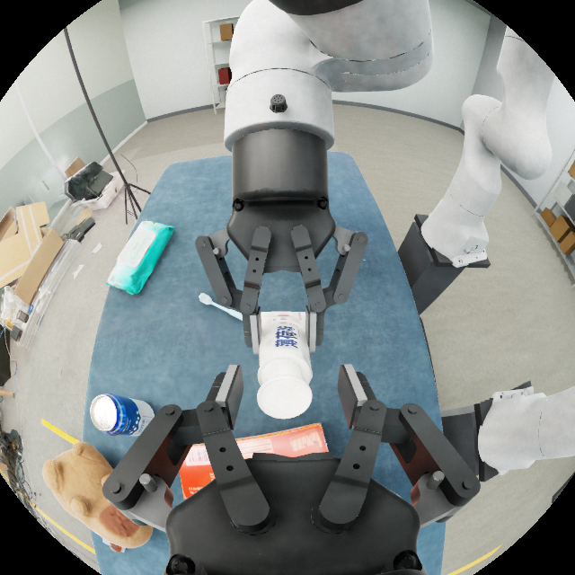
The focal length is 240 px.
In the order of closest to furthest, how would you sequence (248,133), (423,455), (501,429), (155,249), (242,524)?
(242,524), (423,455), (248,133), (501,429), (155,249)

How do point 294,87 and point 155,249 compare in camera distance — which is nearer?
point 294,87

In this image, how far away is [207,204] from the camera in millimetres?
605

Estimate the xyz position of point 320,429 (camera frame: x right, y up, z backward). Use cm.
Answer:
(4.5, -19.6, -28.4)

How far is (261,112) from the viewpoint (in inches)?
4.77

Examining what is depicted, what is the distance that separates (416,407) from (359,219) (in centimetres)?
54.4

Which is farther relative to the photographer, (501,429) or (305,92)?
(501,429)

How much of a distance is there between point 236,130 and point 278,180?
4.9 centimetres

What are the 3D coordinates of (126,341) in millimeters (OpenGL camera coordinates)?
(-330, -111, -396)

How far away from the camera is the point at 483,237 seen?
17.24 inches

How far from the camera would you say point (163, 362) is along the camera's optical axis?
379 millimetres

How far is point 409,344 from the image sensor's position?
396 mm

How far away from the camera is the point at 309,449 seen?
0.268 metres

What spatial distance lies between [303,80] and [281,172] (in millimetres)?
73

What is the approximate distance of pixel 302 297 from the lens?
17.74 inches

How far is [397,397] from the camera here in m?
0.346

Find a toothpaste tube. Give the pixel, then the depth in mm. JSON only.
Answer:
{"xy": [283, 332], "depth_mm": 181}

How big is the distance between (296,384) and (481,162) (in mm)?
536
